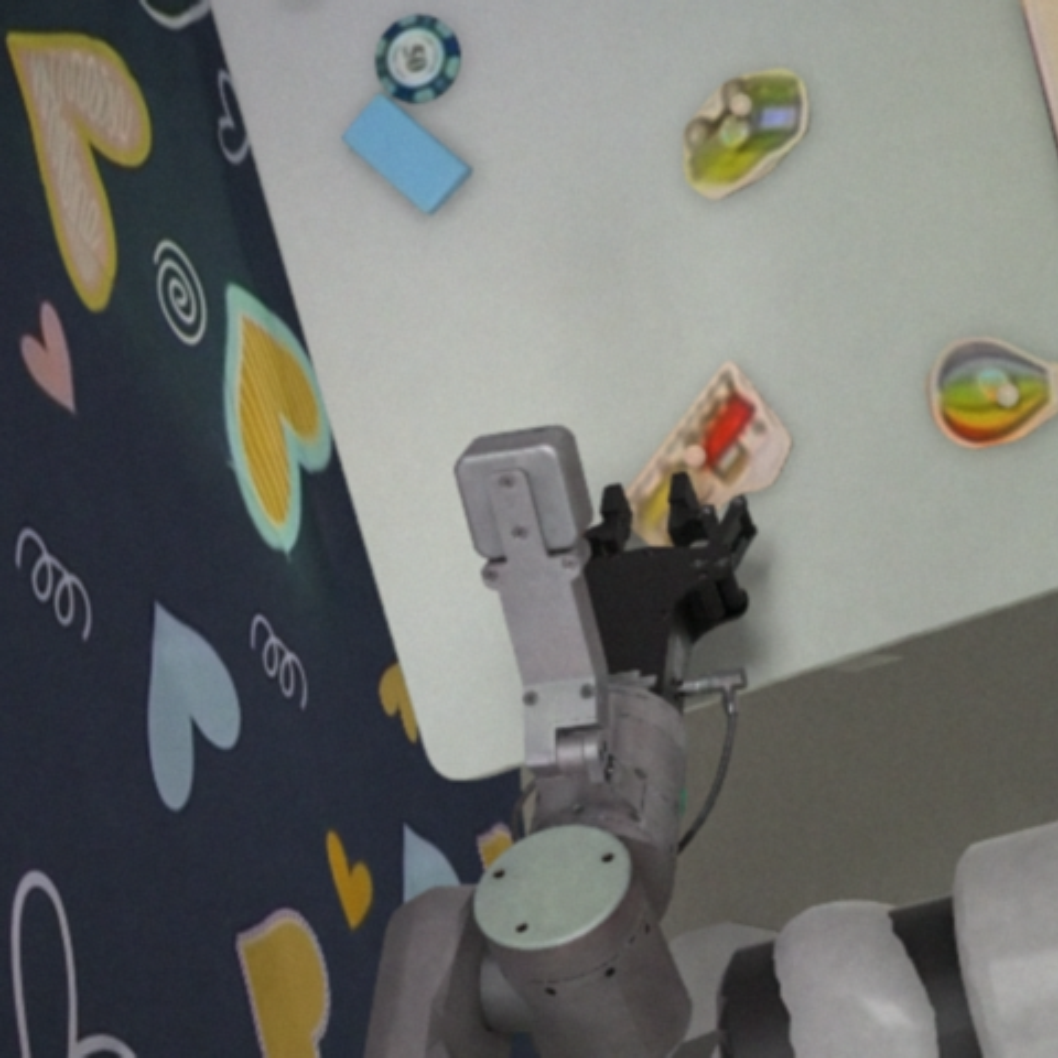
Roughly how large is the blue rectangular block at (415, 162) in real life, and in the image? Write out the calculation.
Physical size ≈ 5.8 cm
Edges: (359, 114), (451, 193)
Size in the image = √((451 − 359)² + (193 − 114)²) = 121 px
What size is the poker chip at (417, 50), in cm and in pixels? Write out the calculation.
Physical size ≈ 4.0 cm
Edges: (417, 15), (417, 103)
Size in the image = 103 − 15 = 88 px
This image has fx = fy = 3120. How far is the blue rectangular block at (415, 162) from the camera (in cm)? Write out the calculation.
Depth = focal length × physical size / size in the image = 3120 × 5.8 / 121 = 149.6 cm
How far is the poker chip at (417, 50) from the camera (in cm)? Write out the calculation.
Depth = focal length × physical size / size in the image = 3120 × 4.0 / 88 = 141.8 cm
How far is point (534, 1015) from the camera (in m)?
1.12
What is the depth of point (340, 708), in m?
1.40
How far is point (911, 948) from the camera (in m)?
0.88
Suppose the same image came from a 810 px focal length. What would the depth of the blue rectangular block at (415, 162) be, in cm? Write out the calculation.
Depth = focal length × physical size / size in the image = 810 × 5.8 / 121 = 38.8 cm
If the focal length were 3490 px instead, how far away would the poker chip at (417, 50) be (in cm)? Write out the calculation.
Depth = focal length × physical size / size in the image = 3490 × 4.0 / 88 = 158.6 cm
